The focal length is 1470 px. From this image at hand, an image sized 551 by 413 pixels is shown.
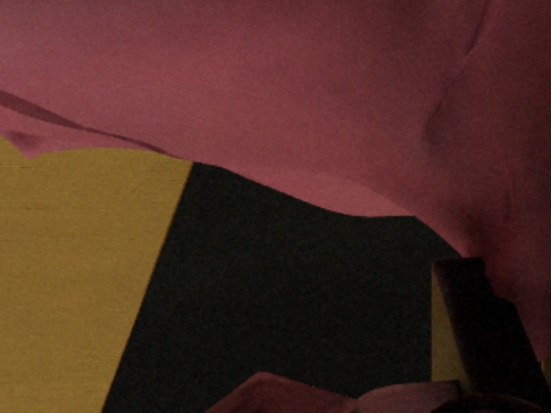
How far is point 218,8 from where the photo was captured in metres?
0.157

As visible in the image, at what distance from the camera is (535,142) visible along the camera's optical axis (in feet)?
0.505

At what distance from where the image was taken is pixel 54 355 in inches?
23.77

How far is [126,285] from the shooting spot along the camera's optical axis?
1.842 ft

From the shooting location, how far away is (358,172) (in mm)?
190

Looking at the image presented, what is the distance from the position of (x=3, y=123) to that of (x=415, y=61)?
0.082 m

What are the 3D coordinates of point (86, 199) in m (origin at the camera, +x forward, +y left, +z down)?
(0.503, 0.065, -0.002)

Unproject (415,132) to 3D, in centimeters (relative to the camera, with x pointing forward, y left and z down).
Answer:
(16.6, -1.6, -0.8)

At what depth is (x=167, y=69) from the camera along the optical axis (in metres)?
0.179

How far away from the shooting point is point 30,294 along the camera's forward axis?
0.556 metres

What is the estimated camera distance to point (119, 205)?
511mm

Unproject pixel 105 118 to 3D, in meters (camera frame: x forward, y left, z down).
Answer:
(0.196, 0.023, -0.012)

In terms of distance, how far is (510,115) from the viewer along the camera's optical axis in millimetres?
154
